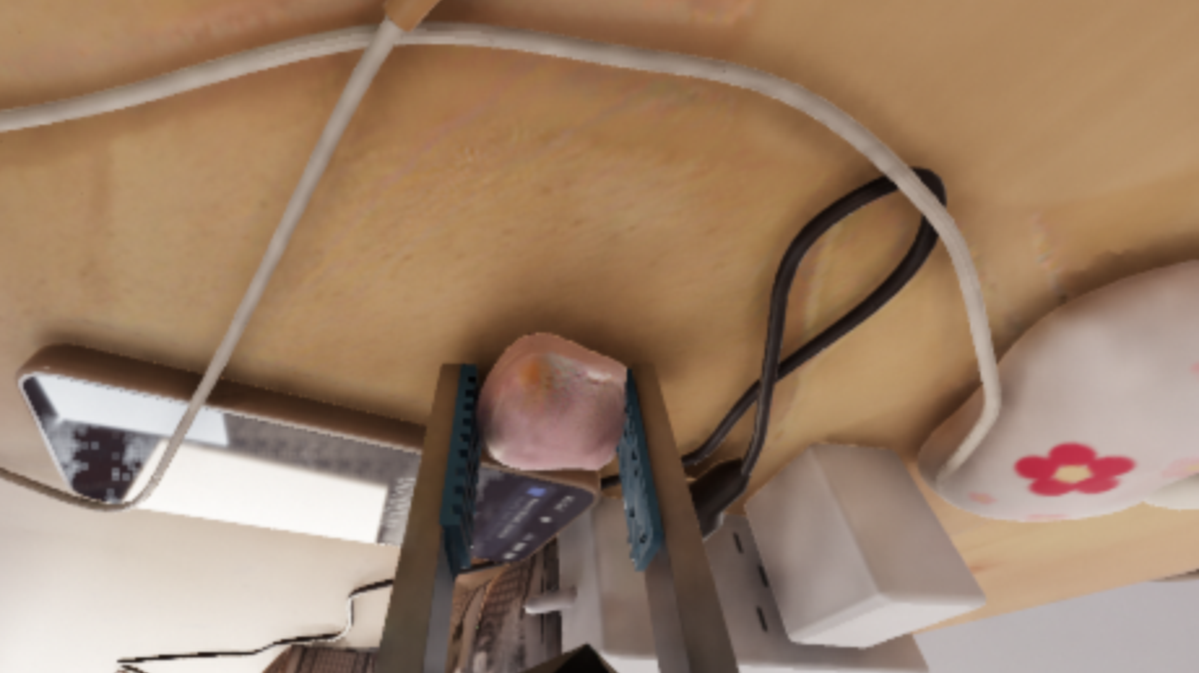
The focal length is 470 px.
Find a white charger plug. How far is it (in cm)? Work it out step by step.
Pixel: (838, 585)
Edges: (765, 571), (933, 512)
Span in pixels = √((933 - 765)² + (571 - 512)²) = 178 px
Physical span ≈ 5.4 cm
Depth = focal length × physical span / span in pixels = 470 × 5.4 / 178 = 14.3 cm
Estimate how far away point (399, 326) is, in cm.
11.6
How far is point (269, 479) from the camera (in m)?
0.15
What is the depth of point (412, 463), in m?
0.14
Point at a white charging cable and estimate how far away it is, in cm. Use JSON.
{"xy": [407, 9], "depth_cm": 6.4}
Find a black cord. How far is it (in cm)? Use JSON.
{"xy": [729, 484], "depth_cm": 15.0}
